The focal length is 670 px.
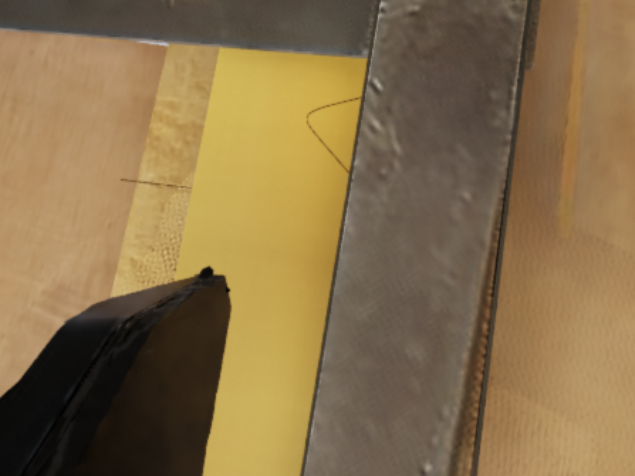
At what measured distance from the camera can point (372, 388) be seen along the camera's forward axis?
14.3cm

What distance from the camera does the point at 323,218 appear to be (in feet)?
0.550

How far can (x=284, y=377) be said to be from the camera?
161 millimetres

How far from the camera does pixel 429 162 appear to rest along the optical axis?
15.0 cm

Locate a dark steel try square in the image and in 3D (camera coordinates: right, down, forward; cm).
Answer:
(422, 41), at (2.6, -4.6, 15.7)

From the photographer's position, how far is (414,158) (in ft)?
0.497

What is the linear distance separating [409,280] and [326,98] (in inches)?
2.21

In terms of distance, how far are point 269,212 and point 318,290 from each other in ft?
0.077

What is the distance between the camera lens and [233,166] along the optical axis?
0.173 meters

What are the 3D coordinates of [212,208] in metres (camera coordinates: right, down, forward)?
(-0.025, -0.007, 0.171)

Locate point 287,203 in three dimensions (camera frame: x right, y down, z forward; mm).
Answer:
(-7, -8, 169)

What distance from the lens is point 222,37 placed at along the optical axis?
177 mm

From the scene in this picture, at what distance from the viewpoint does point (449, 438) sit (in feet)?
0.449

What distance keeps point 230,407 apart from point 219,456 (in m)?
0.012

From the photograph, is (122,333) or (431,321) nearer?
(122,333)

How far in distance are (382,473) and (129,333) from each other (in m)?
0.082
